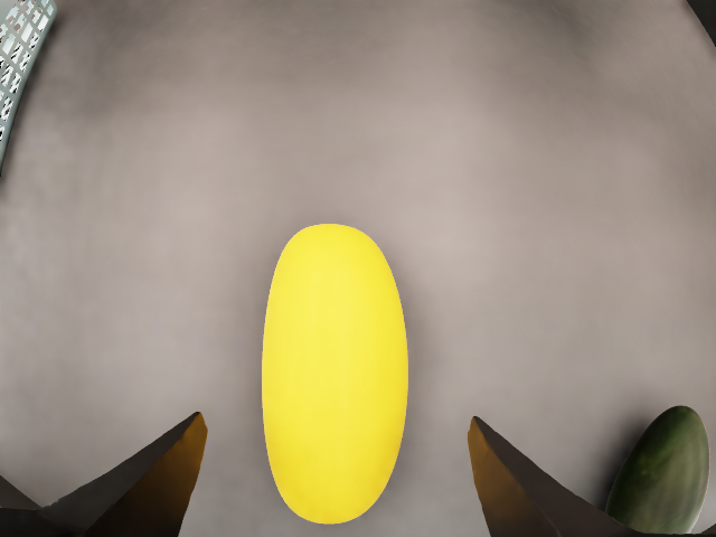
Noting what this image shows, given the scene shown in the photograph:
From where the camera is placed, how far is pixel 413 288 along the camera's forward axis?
0.16 meters

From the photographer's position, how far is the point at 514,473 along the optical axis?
65 millimetres

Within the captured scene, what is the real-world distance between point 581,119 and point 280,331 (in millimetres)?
231

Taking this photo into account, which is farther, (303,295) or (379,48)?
(379,48)

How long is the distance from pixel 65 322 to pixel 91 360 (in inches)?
1.31

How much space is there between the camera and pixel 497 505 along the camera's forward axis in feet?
0.23

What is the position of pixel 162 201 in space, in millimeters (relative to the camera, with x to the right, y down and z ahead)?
(-112, -38, 170)

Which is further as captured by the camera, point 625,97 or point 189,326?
point 625,97

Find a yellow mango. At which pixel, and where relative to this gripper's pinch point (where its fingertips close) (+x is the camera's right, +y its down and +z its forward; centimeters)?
[345, 327], offset (0.3, -3.2, 1.1)

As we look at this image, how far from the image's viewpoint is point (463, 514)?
0.14 m

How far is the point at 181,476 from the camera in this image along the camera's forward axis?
0.246 ft

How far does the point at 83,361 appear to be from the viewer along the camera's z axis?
6.03 inches

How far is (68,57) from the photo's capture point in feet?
0.64

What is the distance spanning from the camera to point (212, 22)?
0.640ft

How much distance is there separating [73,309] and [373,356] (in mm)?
189

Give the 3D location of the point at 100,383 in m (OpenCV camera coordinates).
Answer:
(-0.151, 0.067, 0.152)

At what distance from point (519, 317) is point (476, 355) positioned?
0.03 metres
